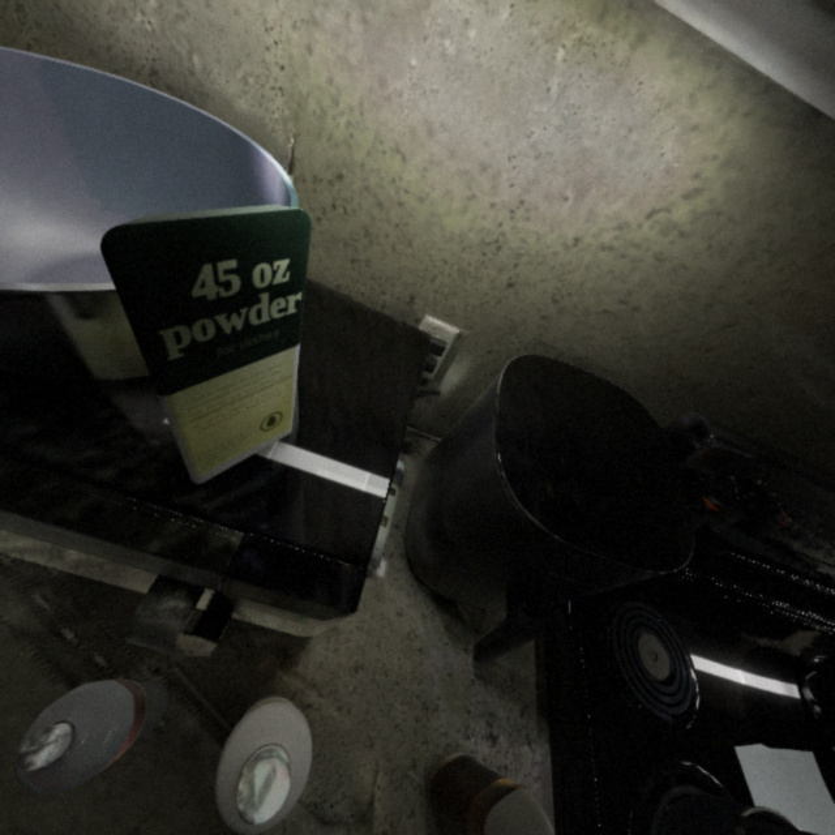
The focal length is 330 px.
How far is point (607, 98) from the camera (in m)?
0.284
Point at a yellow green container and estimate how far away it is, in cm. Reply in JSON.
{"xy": [218, 358], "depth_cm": 16.3}
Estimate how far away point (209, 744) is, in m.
0.357
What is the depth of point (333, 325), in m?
0.378
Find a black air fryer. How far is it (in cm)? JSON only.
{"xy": [514, 535], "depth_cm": 33.4}
